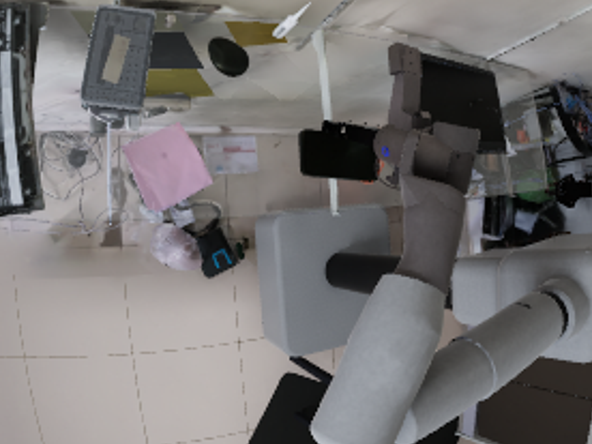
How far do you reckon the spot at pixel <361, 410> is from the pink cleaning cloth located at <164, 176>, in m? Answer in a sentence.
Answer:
That's roughly 0.42 metres.
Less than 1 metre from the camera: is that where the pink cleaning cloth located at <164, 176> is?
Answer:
yep
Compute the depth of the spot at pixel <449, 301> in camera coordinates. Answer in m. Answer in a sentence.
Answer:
Its depth is about 0.89 metres.
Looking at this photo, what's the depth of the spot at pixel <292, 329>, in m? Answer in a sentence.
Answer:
It's about 1.35 metres away.
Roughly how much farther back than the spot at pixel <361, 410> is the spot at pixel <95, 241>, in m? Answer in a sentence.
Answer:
I'd say 0.95 metres.
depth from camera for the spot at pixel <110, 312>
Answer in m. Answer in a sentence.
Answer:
It's 1.33 metres away.
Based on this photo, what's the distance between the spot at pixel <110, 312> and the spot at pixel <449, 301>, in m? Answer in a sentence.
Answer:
They're about 1.11 metres apart.
